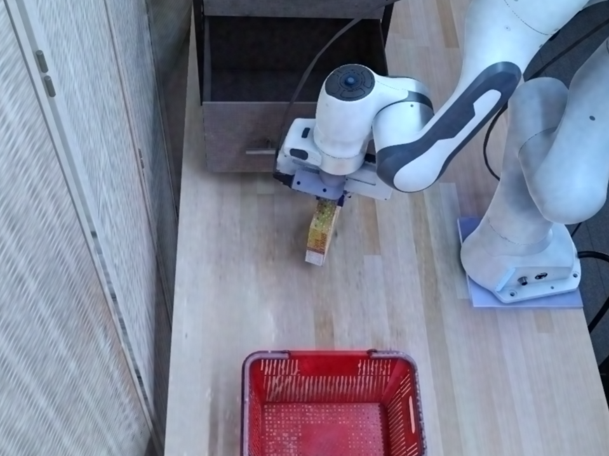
How far is the red basket seen at <319, 361> to the spot at pixel <362, 107>? (in m) Answer: 0.4 m
camera to the spot at pixel <491, 210> distance pls
(in m) Answer: 1.4 m
Compute the depth difference, the spot at pixel <508, 288> minus the red basket seen at <319, 361>. (in m) Answer: 0.2 m
Let me know the depth of the spot at pixel <301, 375>. (in m) Answer: 1.3 m
Estimate depth: the spot at pixel <575, 235>. (in m) Answer: 2.5 m
Tell me how far into the scene the spot at pixel <362, 107> sits, measured from the camera. (in m) Answer: 1.1 m
How far is the spot at pixel <488, 132> located from the spot at pixel <301, 375>? (in m) Answer: 0.6 m
